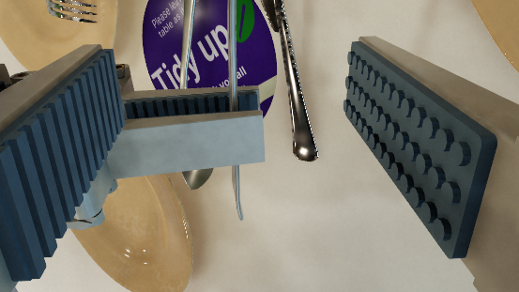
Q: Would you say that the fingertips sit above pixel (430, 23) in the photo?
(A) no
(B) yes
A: A
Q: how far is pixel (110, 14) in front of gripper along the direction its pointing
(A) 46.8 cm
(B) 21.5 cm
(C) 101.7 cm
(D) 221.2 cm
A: B
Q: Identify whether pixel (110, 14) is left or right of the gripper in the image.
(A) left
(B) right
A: A
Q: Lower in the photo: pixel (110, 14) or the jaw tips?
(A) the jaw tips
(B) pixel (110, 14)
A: A
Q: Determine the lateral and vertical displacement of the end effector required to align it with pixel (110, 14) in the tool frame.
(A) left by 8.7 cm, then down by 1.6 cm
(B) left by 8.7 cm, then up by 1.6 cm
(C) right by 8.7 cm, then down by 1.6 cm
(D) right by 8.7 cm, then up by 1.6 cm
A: A
